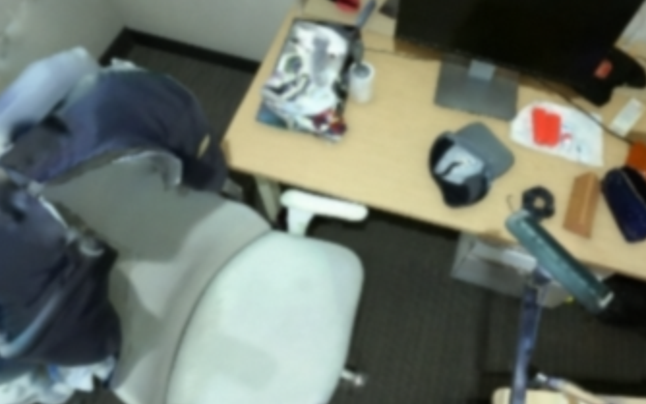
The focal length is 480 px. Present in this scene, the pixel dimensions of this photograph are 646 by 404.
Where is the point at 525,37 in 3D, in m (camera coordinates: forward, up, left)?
(1.084, 0.408, -0.508)

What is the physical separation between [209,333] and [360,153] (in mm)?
627

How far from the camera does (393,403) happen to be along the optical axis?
1.804m

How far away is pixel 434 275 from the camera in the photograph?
6.400ft

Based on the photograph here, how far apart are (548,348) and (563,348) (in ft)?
0.196

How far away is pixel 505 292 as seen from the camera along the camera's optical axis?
1.838m

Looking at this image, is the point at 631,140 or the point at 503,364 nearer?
the point at 631,140

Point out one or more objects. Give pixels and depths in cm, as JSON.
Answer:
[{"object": "white cloth", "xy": [523, 136], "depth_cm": 129.9}, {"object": "black computer monitor", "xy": [503, 28], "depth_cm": 108.2}, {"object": "chair", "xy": [219, 379], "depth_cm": 141.3}, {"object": "grey cap", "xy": [461, 173], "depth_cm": 127.0}]

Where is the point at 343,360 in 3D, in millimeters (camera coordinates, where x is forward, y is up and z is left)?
(1421, -409, -79)

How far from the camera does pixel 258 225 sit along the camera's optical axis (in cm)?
149.4

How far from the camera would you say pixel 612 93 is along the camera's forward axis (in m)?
1.331

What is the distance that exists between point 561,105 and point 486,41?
379mm

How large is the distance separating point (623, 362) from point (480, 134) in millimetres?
1149

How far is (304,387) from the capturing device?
1.388m

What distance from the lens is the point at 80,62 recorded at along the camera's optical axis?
2.920ft

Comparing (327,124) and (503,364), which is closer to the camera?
(327,124)

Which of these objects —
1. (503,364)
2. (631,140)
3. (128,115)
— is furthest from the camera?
(503,364)

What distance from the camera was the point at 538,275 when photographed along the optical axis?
0.701m
